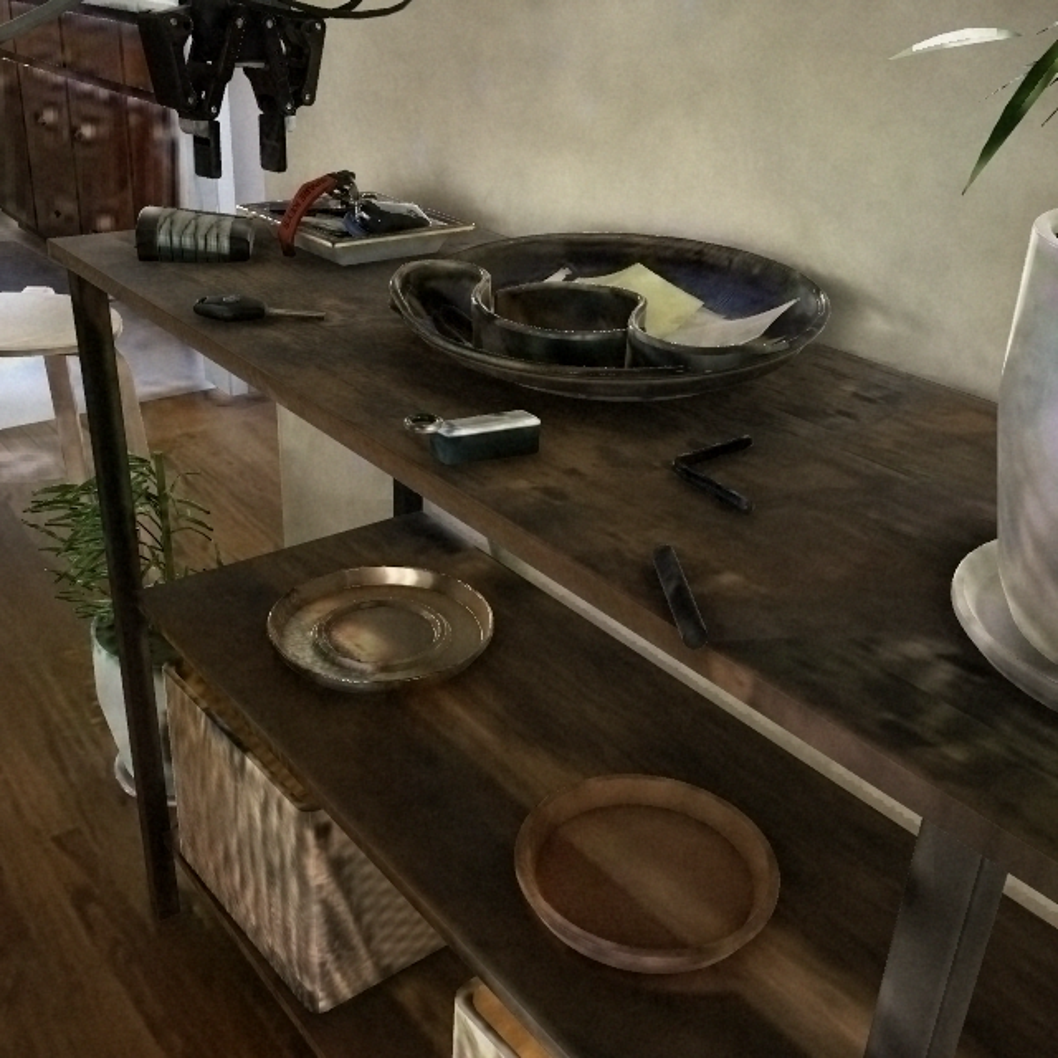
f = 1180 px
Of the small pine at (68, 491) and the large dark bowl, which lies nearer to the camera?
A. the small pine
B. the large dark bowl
B. the large dark bowl
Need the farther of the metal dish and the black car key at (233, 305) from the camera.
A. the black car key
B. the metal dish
B. the metal dish
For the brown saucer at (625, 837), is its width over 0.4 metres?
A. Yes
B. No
B. No
